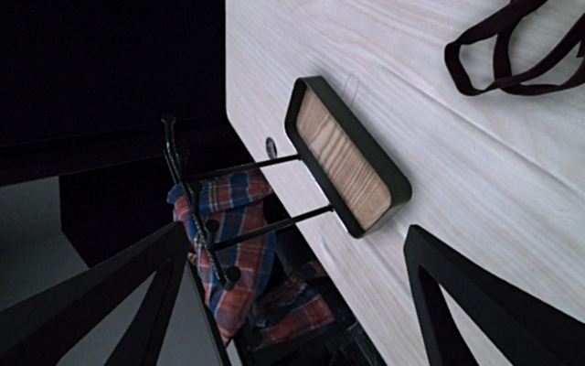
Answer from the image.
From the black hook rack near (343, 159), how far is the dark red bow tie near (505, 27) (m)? I get 0.204 m.
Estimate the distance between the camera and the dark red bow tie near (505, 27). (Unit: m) Approximately 0.167 m.
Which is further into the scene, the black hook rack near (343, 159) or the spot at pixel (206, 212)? The spot at pixel (206, 212) is farther.
